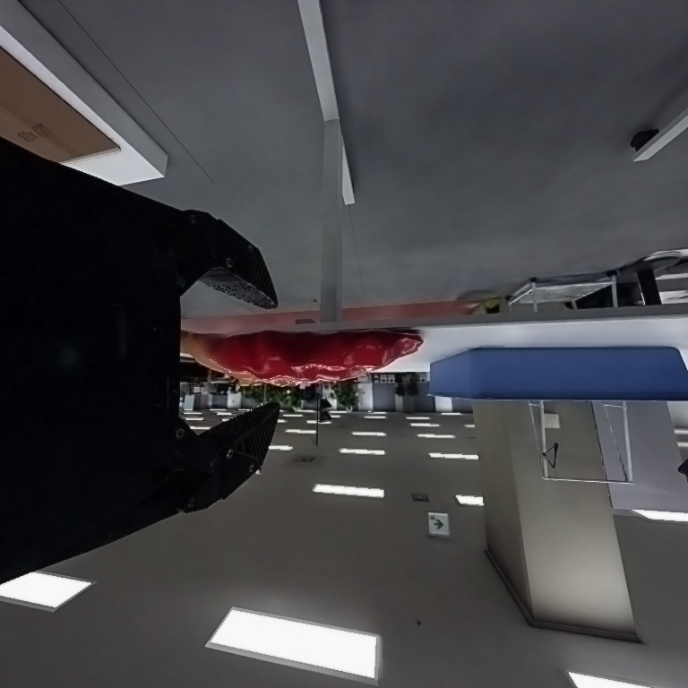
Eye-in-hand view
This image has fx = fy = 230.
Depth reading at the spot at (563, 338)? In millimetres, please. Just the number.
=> 265
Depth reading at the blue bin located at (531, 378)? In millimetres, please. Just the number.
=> 299
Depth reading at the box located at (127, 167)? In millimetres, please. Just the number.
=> 780
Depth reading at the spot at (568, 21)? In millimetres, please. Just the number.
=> 534
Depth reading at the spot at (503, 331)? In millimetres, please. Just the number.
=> 234
